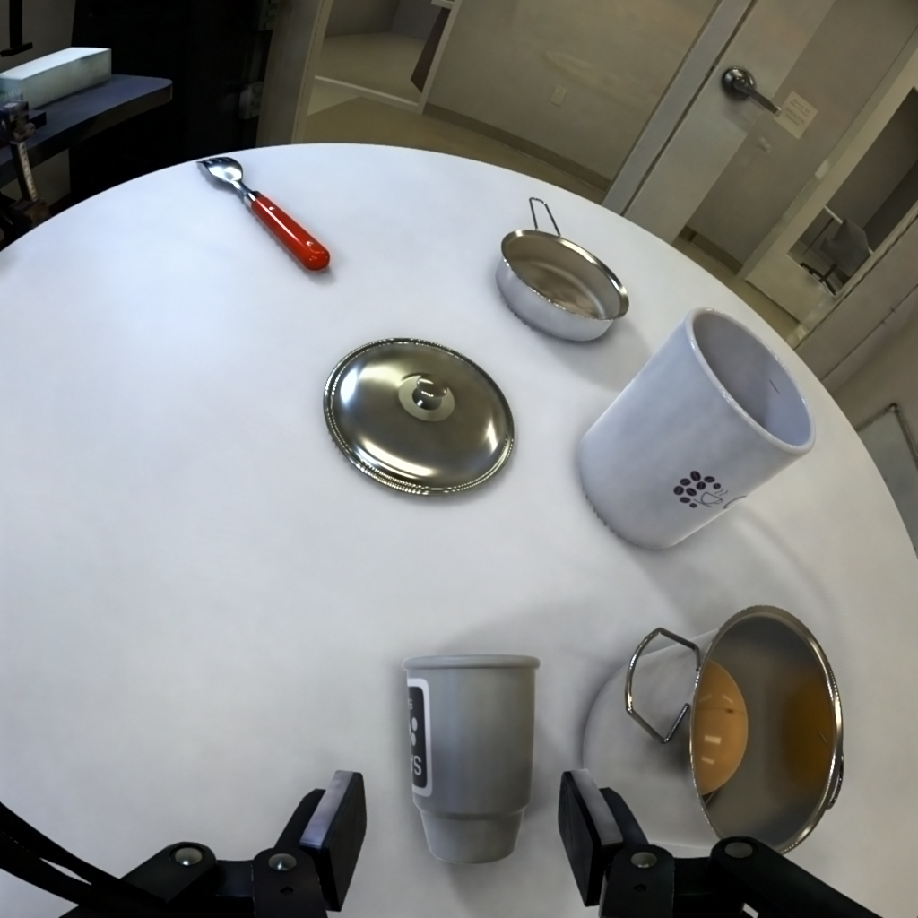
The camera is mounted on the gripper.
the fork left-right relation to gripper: left
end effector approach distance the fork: 12.3 cm
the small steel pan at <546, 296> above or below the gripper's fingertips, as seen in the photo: above
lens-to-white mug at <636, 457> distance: 20.2 cm
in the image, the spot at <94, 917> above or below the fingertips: below
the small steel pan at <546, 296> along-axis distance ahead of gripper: 18.9 cm
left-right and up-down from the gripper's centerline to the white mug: right 7.8 cm, up 10.4 cm
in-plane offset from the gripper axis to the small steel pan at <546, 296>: right 6.2 cm, up 23.4 cm
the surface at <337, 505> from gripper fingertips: 12.2 cm
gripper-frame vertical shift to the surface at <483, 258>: up 26.4 cm
